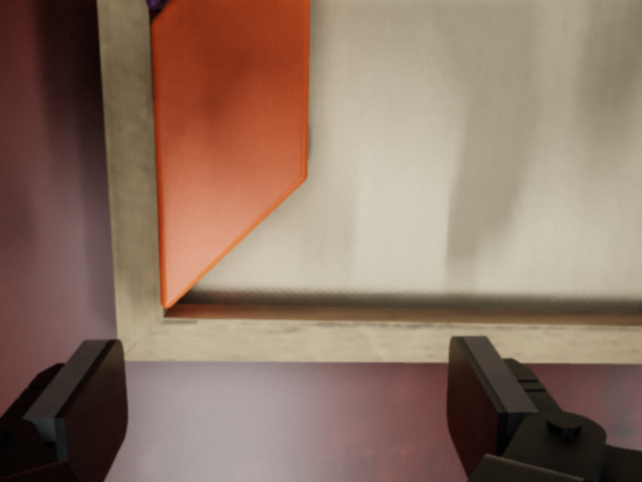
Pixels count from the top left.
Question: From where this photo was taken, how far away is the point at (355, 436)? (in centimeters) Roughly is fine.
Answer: 20 centimeters

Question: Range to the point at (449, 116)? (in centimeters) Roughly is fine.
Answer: 17 centimeters

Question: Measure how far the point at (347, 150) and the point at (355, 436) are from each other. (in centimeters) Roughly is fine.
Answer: 8 centimeters

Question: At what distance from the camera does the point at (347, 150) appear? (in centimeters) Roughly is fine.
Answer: 17 centimeters

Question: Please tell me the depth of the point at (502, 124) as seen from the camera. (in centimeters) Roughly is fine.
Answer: 17 centimeters

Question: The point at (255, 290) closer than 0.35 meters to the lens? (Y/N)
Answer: Y

